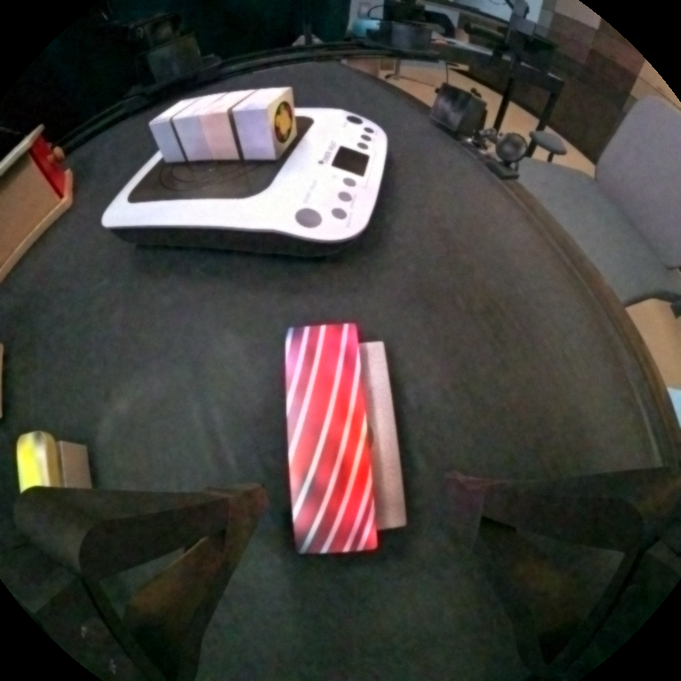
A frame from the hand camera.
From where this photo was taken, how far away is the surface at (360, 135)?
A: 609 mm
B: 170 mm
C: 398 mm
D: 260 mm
B

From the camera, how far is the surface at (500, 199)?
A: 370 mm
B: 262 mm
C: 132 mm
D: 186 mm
D

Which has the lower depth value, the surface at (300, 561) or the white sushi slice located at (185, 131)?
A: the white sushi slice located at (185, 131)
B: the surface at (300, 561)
B

